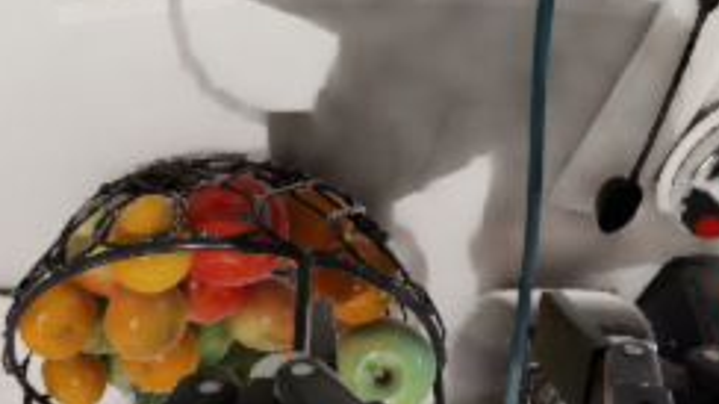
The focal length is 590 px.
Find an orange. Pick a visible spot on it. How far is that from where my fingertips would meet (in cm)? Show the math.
Where the fingertips would meet: at (435, 320), depth ~ 16.9 cm
Orange: at (157, 331), depth ~ 33.4 cm
Forward = object depth - fingertip depth = 33.4 - 16.9 = 16.5 cm
Right of the fingertips ~ -12.7 cm
Down from the fingertips ~ 2.2 cm
Total distance = sqrt(forward**2 + right**2 + down**2) = sqrt(16.5**2 + (-12.7)**2 + 2.2**2) = 20.9 cm
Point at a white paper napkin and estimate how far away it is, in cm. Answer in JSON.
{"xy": [576, 190], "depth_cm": 41.7}
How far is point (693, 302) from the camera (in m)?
0.457
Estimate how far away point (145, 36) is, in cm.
30.3
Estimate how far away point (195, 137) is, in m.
0.363
